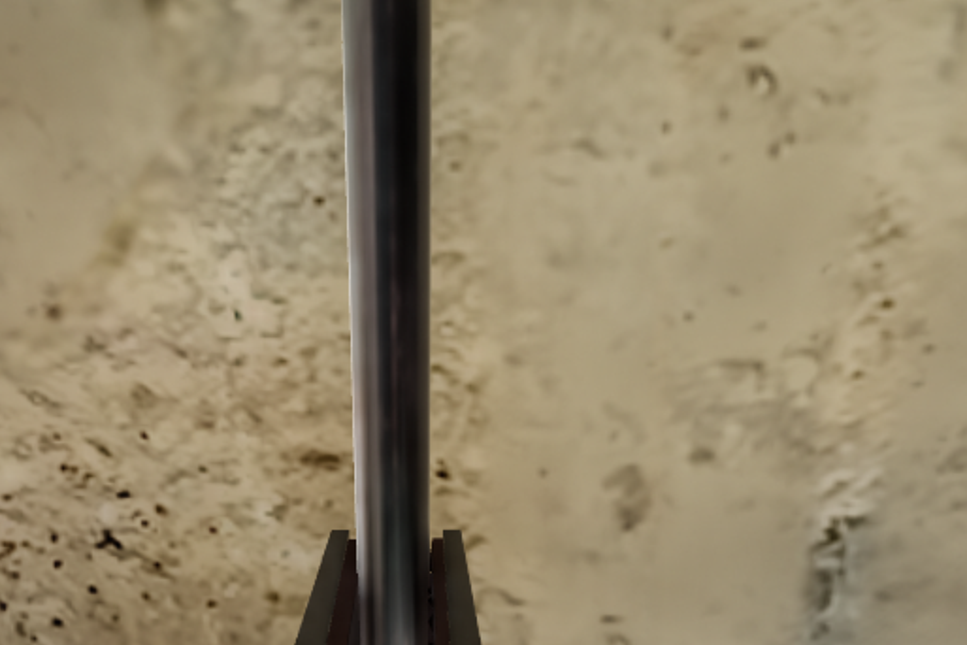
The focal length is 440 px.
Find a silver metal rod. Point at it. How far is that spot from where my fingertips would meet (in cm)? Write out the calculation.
Where the fingertips would meet: at (396, 579), depth ≈ 8.3 cm
Silver metal rod: at (391, 87), depth ≈ 5.6 cm
Forward = object depth − fingertip depth = 5.6 − 8.3 = -2.7 cm
Right of the fingertips ≈ 0.1 cm
Down from the fingertips ≈ -8.2 cm
Total distance = √(forward² + right² + down²) = √((-2.7)² + 0.1² + (-8.2)²) = 8.6 cm
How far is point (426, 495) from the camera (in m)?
0.070
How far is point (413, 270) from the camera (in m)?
0.061
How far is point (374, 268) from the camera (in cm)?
6.0
